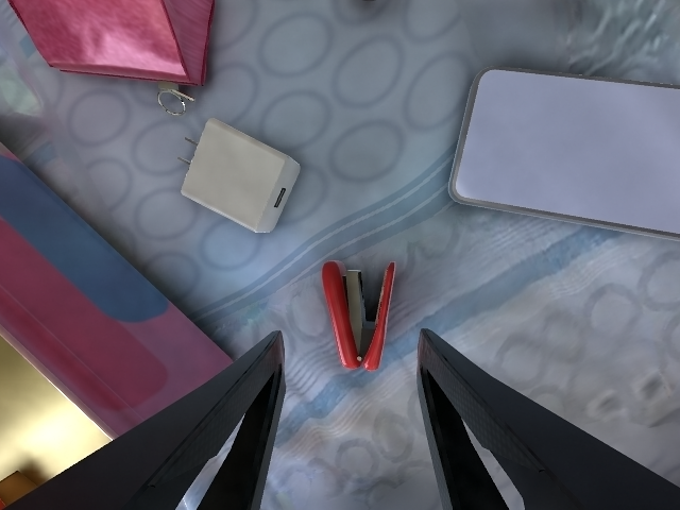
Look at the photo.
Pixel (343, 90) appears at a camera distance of 15.5 cm.
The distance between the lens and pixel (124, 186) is 18.9 cm.
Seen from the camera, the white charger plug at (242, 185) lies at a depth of 14.5 cm.
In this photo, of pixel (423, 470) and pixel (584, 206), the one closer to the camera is pixel (584, 206).
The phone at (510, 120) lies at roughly 12.9 cm from the camera.
